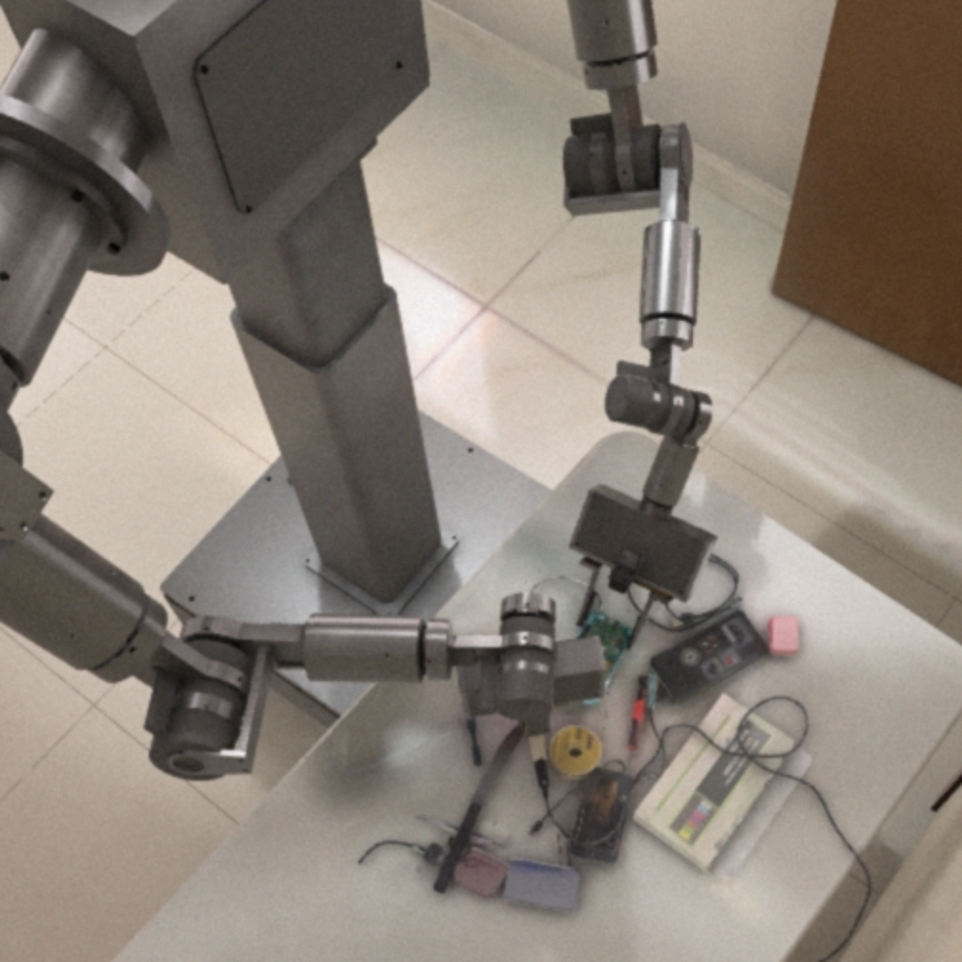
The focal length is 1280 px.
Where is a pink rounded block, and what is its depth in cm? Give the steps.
Pixel: (481, 867)
Endpoints: (460, 861), (501, 884)
Apparent size = √((501 - 460)² + (884 - 861)²) = 47 px
Actual size ≈ 5.7 cm
Distance = focal length × actual size / apparent size = 1280 × 5.7 / 47 = 155.2 cm
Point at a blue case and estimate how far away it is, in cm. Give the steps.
Pixel: (543, 878)
Endpoints: (507, 878), (578, 891)
Apparent size = √((578 - 507)² + (891 - 878)²) = 72 px
Actual size ≈ 8.4 cm
Distance = focal length × actual size / apparent size = 1280 × 8.4 / 72 = 149.3 cm
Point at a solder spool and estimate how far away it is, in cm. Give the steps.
Pixel: (562, 741)
Endpoints: (575, 725), (575, 780)
Apparent size = 780 - 725 = 55 px
Actual size ≈ 6.8 cm
Distance = focal length × actual size / apparent size = 1280 × 6.8 / 55 = 158.3 cm
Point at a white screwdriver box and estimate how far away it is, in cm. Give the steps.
Pixel: (705, 800)
Endpoints: (679, 851), (745, 756)
Apparent size = √((745 - 679)² + (851 - 756)²) = 116 px
Actual size ≈ 14.4 cm
Distance = focal length × actual size / apparent size = 1280 × 14.4 / 116 = 158.9 cm
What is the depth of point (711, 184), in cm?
295.1
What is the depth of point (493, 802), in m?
1.560
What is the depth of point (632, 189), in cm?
155.9
